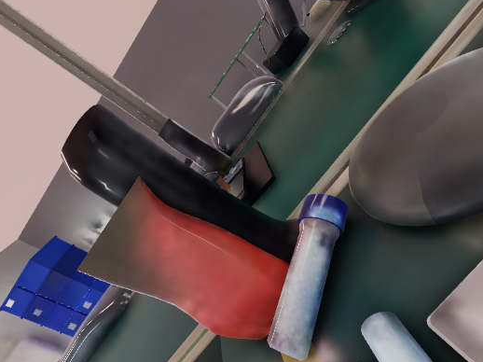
Operator: Compare the small bottle seen at (295, 294) with the red tapered wedge: which one is closer to the camera?
Robot: The small bottle
Operator: Grasp planning: width of the small bottle seen at (295, 294)?
Robot: 0.026 meters
